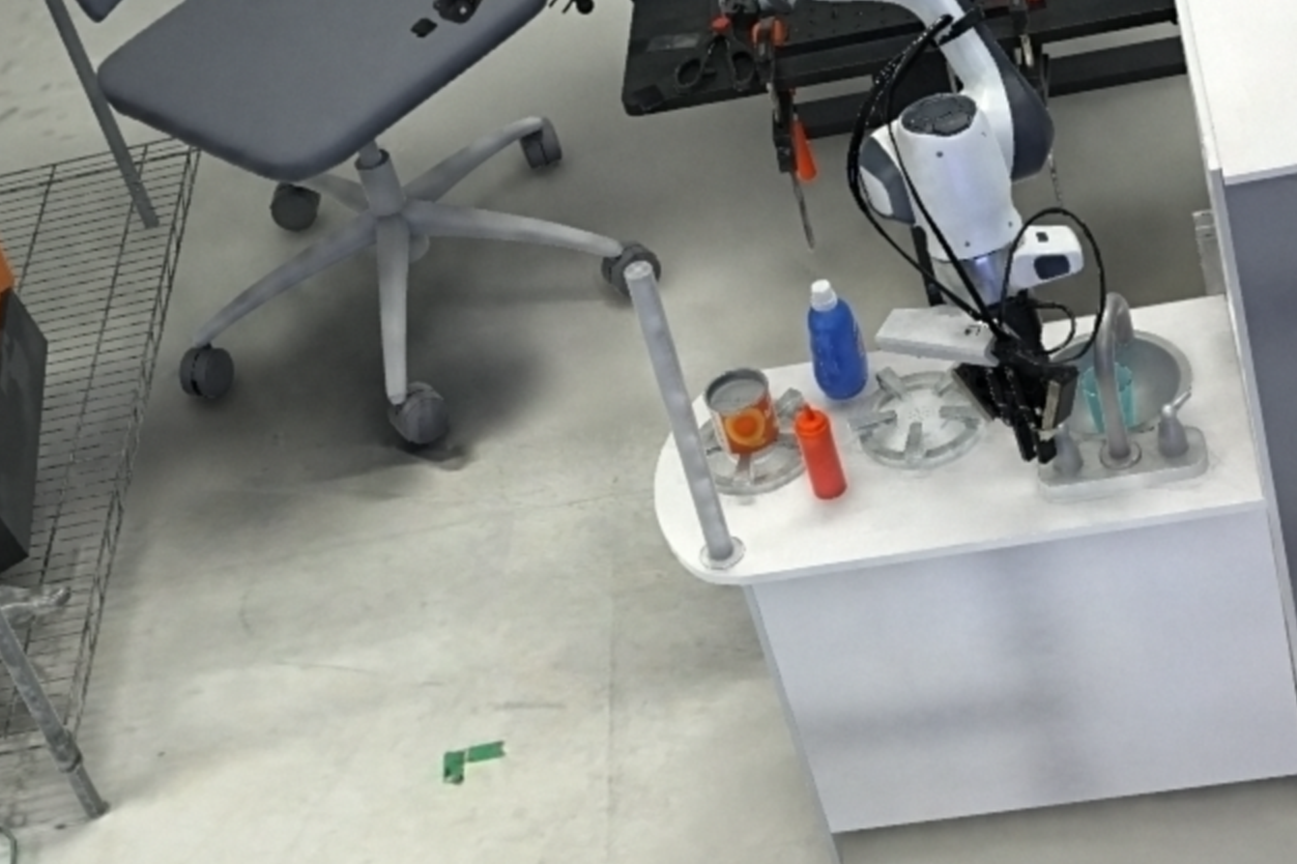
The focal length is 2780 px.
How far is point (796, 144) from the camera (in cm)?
287.8
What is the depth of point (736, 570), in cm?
265.5
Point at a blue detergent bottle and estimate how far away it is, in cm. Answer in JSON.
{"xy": [833, 371], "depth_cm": 277.0}
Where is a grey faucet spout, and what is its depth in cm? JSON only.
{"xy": [1105, 373], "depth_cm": 254.3}
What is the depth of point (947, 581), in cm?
264.3
